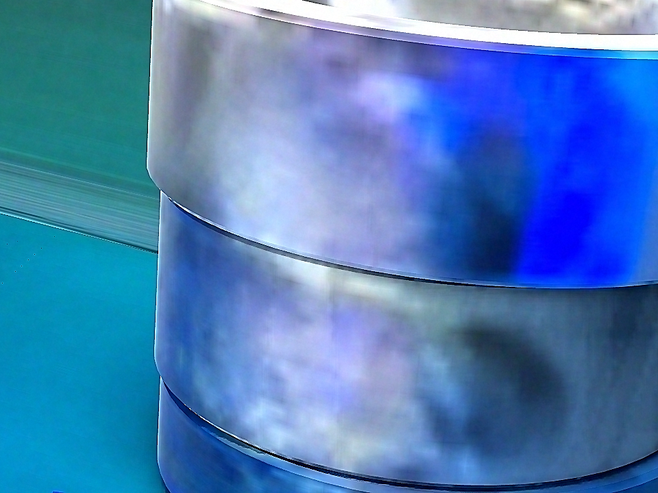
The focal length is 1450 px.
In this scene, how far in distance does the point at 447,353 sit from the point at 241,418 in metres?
0.037

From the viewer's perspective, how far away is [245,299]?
0.730 feet

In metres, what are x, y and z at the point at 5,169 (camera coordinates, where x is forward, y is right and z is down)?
(0.438, -0.097, -0.023)

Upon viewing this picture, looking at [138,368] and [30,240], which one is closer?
[138,368]

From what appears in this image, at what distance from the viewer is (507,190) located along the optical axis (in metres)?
0.201

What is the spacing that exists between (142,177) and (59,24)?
0.259m

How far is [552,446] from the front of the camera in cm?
22.1

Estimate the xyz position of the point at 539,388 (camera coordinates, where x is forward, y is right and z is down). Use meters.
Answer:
(0.216, 0.032, 0.021)

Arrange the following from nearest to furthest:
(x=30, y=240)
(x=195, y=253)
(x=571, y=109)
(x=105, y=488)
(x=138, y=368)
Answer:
(x=571, y=109) → (x=195, y=253) → (x=105, y=488) → (x=138, y=368) → (x=30, y=240)

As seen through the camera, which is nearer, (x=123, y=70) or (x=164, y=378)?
(x=164, y=378)

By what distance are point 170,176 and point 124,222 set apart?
0.552 ft

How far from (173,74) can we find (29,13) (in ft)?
1.658

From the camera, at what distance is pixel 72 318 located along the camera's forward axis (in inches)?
12.93

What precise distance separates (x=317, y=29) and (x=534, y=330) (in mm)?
54

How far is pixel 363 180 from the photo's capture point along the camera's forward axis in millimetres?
205

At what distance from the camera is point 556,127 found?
0.199 meters

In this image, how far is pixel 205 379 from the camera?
23.3 cm

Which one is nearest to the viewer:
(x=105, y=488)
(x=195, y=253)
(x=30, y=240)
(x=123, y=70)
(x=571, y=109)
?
(x=571, y=109)

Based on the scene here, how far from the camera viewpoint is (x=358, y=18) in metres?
0.205

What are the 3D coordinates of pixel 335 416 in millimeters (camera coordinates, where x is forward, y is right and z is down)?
(219, 1, 26)

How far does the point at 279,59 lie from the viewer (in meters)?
0.206

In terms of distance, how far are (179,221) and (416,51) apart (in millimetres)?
57

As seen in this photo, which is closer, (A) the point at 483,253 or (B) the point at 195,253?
(A) the point at 483,253
